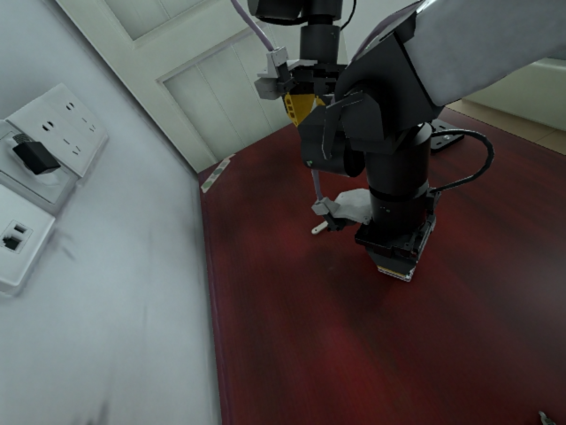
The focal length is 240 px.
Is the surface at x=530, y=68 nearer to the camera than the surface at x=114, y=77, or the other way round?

The surface at x=114, y=77.

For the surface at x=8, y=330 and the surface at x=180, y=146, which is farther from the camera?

The surface at x=180, y=146.

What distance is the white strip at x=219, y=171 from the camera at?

28.7 inches.

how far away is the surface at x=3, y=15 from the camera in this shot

14.0 inches.

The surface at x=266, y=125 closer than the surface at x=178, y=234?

No.

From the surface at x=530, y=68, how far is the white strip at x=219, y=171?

63.8 inches.

